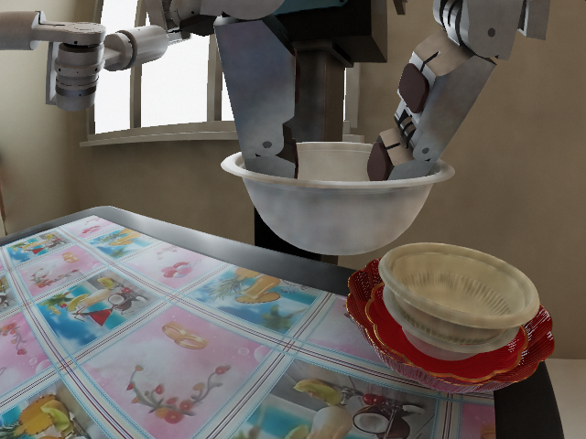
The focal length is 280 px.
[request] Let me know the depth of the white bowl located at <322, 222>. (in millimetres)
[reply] 138 mm
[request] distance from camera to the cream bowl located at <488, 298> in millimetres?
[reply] 225 mm
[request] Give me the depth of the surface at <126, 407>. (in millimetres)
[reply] 148 mm
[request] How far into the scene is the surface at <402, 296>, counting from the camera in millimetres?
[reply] 180 mm
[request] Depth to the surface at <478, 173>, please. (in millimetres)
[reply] 859 mm
